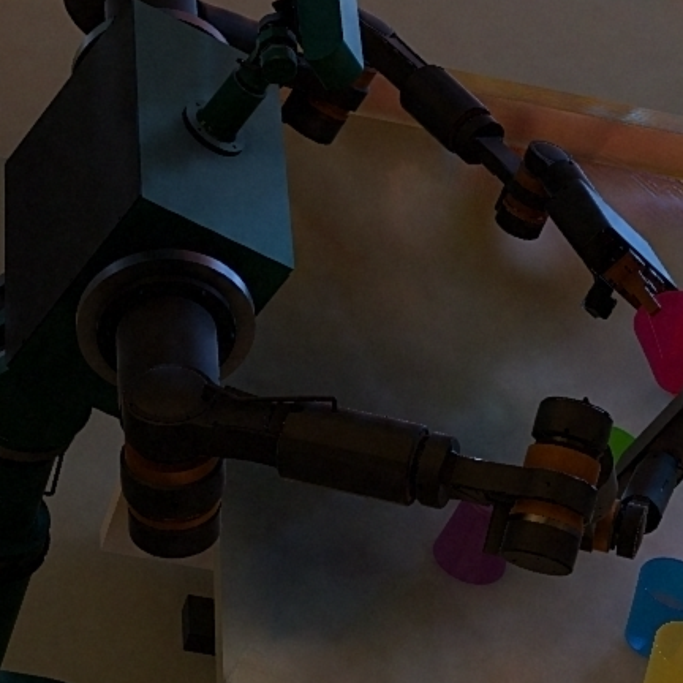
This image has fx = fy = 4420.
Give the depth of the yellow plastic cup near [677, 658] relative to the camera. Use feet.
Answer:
Approx. 14.8 feet.
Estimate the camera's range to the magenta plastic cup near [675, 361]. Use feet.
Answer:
Approx. 14.4 feet.
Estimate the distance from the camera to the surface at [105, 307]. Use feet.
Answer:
Approx. 13.4 feet.
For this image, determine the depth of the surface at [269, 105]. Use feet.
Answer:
Approx. 14.1 feet.
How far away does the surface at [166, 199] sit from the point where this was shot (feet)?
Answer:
Approx. 13.4 feet.
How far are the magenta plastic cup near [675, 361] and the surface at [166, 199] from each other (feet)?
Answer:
Approx. 2.0 feet.
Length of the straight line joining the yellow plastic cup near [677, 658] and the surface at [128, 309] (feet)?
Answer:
Approx. 2.5 feet.
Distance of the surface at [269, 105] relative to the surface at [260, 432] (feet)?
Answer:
Approx. 1.8 feet.
